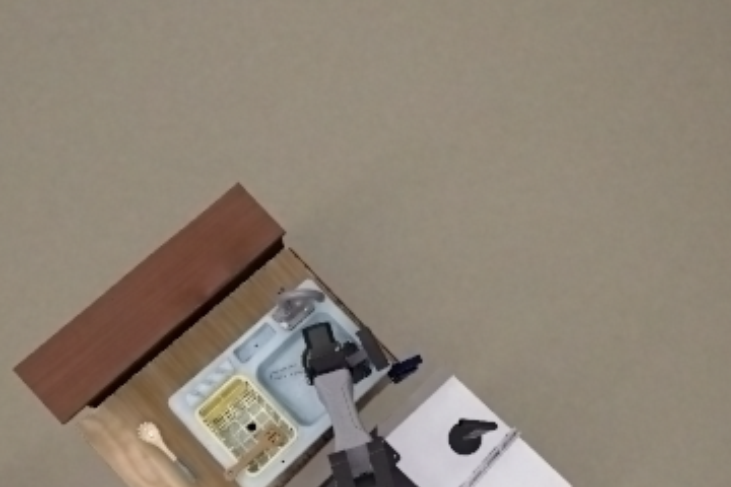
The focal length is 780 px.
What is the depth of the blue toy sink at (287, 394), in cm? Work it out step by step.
Actual size ≈ 26.8 cm
Opposite edges: (235, 341), (324, 432)
Apparent size = √((324 - 235)² + (432 - 341)²) = 127 px
Distance = focal length × actual size / apparent size = 780 × 26.8 / 127 = 164.6 cm
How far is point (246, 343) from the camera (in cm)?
166.5
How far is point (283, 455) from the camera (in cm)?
159.6
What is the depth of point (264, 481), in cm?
158.0
